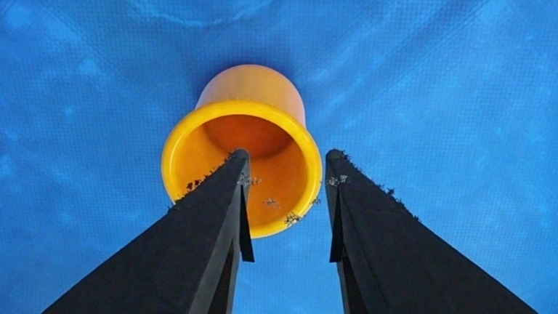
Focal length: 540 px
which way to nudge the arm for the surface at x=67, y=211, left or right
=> left
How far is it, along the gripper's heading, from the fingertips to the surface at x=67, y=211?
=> around 8.2 cm
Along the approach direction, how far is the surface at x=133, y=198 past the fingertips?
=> around 8.3 cm
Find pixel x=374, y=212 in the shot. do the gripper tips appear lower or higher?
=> higher
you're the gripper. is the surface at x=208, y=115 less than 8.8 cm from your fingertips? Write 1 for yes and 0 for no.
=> 1
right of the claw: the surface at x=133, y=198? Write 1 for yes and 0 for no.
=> 0
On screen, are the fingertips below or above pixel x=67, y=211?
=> above
